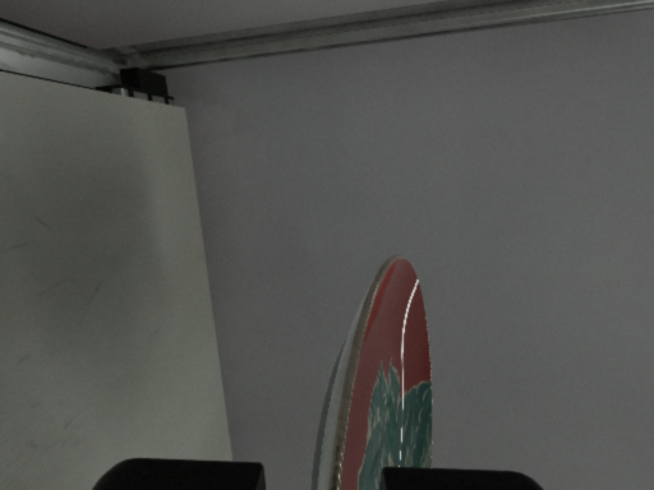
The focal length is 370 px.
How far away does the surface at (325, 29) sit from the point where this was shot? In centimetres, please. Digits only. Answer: 38.6
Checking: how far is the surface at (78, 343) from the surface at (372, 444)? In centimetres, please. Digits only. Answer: 25.3
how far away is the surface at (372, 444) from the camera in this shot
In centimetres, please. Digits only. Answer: 20.3
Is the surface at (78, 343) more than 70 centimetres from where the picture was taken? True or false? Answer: False.
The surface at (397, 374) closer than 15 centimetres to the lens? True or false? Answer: False.
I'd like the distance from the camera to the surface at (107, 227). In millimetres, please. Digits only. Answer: 338
